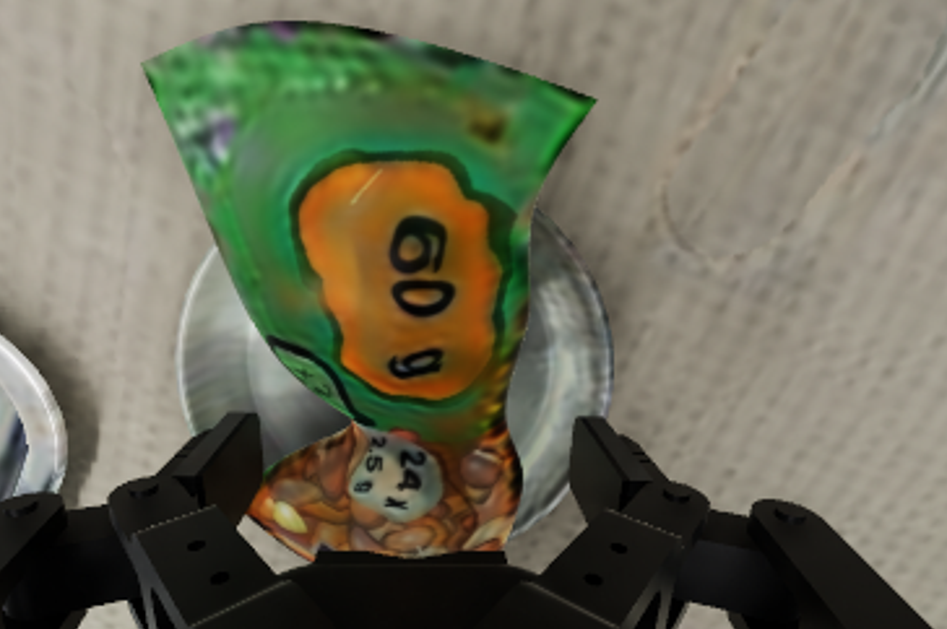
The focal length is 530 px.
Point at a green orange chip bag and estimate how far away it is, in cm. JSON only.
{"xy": [362, 253], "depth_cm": 12.8}
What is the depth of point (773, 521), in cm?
9.6
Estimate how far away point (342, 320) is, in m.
0.137
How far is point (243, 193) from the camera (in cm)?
12.7
